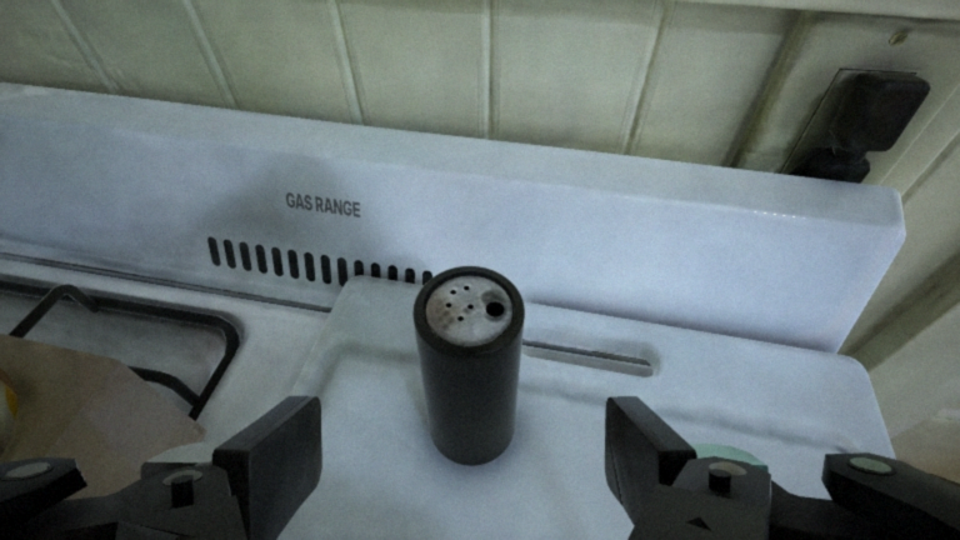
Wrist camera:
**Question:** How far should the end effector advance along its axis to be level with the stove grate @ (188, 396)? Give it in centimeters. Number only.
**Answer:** 14.9

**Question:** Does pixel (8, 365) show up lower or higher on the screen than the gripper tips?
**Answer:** higher

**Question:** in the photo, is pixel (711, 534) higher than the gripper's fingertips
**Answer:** no

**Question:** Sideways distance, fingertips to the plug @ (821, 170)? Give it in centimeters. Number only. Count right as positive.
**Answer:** 18.1

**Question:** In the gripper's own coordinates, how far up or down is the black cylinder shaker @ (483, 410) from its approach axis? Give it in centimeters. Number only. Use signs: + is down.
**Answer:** 1.2

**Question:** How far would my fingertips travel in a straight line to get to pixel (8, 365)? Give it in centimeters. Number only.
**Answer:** 18.3

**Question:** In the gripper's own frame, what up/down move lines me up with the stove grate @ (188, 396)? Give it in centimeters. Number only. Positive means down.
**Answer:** 3.5

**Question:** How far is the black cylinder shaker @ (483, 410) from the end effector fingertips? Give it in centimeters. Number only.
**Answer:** 5.2

